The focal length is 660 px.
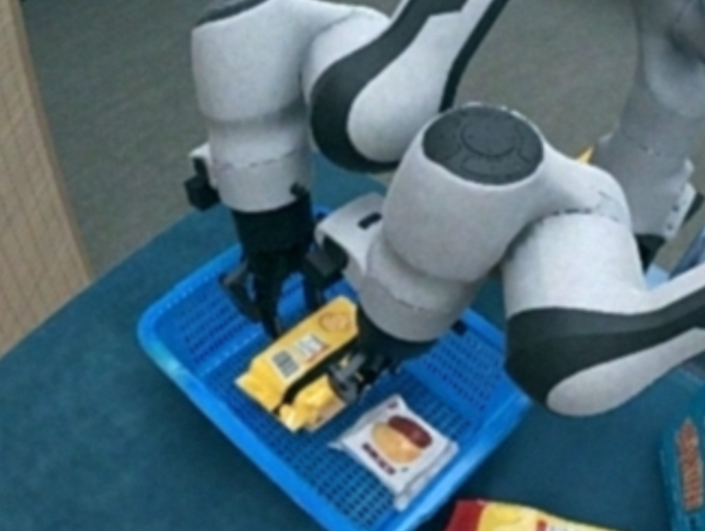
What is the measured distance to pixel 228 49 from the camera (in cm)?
48.1

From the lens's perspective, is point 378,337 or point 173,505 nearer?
point 378,337

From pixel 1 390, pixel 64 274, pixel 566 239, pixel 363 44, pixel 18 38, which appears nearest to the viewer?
pixel 566 239

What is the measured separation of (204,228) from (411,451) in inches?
17.16

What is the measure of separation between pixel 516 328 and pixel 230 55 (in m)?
0.291

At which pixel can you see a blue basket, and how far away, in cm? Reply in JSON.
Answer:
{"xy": [166, 341], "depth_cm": 67.5}

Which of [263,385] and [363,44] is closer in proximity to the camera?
[363,44]

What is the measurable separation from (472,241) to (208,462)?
409 mm

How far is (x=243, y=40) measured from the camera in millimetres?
478

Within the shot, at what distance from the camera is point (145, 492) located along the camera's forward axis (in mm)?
636

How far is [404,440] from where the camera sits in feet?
2.107

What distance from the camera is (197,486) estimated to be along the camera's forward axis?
2.108 feet

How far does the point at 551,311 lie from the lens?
37.4 cm

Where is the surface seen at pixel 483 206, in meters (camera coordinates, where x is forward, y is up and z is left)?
(0.372, 0.034, -0.074)

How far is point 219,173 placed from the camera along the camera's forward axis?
22.10 inches

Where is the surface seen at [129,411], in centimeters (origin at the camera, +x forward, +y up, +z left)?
(70.0, -15.1, 25.2)

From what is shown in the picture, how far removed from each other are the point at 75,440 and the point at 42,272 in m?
0.920

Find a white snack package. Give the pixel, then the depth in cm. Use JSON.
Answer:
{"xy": [407, 438], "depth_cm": 64.4}

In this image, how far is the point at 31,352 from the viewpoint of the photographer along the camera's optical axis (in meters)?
0.751
